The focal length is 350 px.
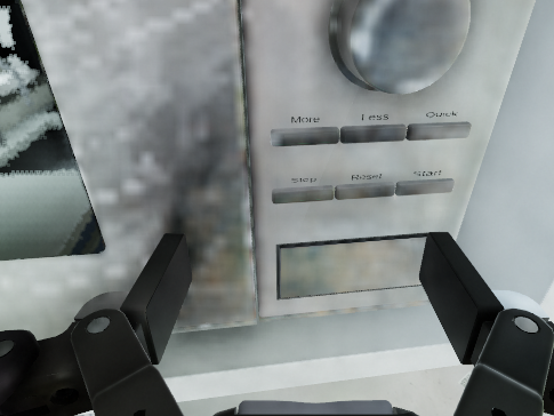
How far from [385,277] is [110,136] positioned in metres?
0.117

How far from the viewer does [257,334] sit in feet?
0.567

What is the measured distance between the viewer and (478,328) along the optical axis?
90 millimetres

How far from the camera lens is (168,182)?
0.373 feet

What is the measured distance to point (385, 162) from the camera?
11.8 centimetres

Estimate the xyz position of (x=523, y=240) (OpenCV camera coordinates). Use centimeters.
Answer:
(11.8, 1.5, 16.2)

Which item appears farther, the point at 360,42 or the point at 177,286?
the point at 177,286

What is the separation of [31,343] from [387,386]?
2.359 ft

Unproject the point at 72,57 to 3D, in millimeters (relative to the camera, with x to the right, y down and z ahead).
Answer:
(-53, -39, 91)

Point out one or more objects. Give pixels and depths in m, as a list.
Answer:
- microwave dial [419, 1]: 0.079 m

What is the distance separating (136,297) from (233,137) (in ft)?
0.173

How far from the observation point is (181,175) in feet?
0.370

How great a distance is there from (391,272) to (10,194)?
139mm

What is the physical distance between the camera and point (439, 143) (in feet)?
0.381

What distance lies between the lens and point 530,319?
0.081m

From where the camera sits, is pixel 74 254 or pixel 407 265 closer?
pixel 74 254

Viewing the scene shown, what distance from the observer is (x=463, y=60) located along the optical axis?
101 millimetres

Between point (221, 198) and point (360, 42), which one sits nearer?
point (360, 42)
